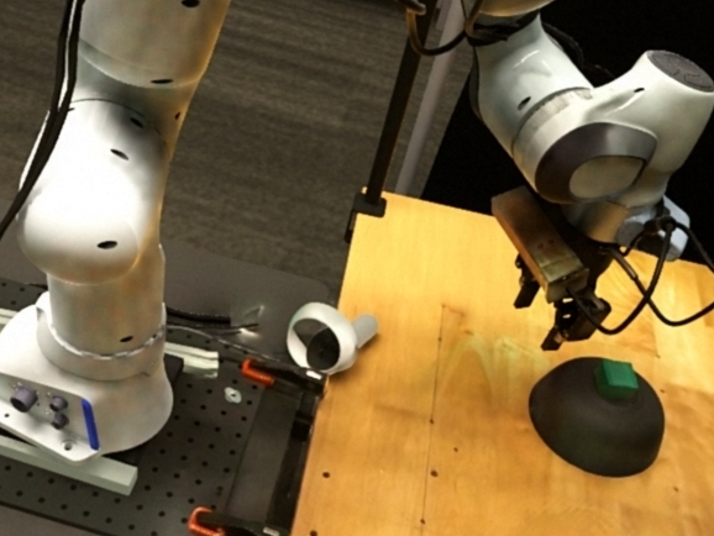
**What's the distance from my viewpoint to the dark bowl @ (596, 434) (cm)? Number only.**
106.5

**Find the distance between the controller @ (326, 350) and the camera. In cm, please. Number only.**
110.0

**What is the distance between the camera and the spot at (134, 408) (cm)? Number only.**
88.5

**distance from camera to the spot at (570, 199) (cm)? Number only.**
83.4

**distance from camera to the spot at (84, 73) (cm)? Number only.**
68.7

**How much distance separates the camera from the spot at (635, 142) (cm)? Number only.**
81.5

**If I'm looking through this camera, how far away is the spot at (19, 199) (cm)? Number only.**
61.9

